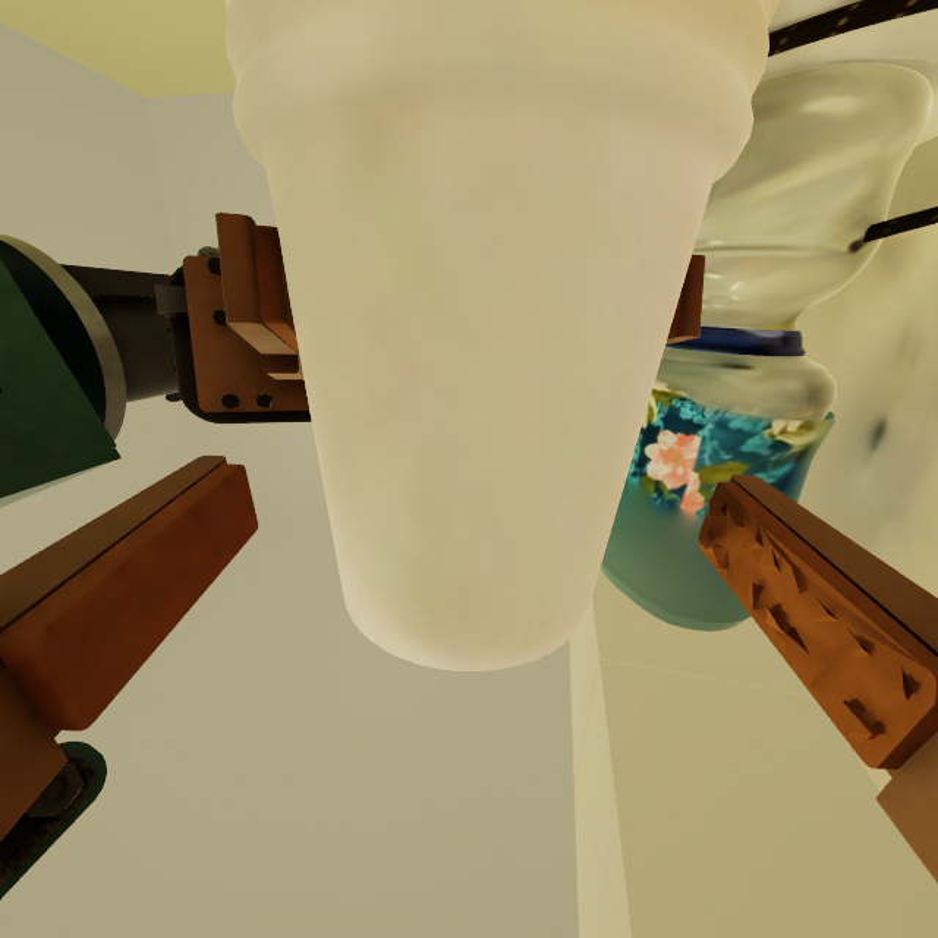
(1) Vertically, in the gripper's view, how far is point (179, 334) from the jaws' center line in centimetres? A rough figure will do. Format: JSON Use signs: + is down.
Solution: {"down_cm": -2}
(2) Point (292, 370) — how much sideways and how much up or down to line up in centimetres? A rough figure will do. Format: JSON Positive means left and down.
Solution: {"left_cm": 4, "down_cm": -1}
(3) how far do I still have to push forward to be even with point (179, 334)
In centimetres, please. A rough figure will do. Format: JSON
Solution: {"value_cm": 6}
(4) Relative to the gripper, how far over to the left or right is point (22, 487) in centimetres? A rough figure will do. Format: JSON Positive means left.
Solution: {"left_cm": 25}
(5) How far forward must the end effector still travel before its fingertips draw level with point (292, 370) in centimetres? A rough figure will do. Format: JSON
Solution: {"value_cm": 3}
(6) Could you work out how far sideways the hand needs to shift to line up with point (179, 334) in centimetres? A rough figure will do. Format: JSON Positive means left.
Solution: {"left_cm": 8}
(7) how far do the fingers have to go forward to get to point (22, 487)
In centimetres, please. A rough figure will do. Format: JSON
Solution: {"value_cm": 13}
